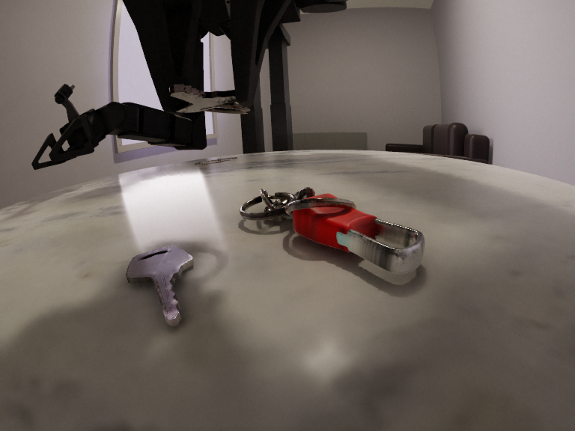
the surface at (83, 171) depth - 121.5 centimeters.
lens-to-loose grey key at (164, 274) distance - 7.1 centimeters.
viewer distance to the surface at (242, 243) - 9.8 centimeters.
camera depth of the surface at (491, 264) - 6.6 centimeters.
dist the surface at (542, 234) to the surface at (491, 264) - 5.8 centimeters.
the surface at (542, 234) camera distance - 7.9 centimeters.
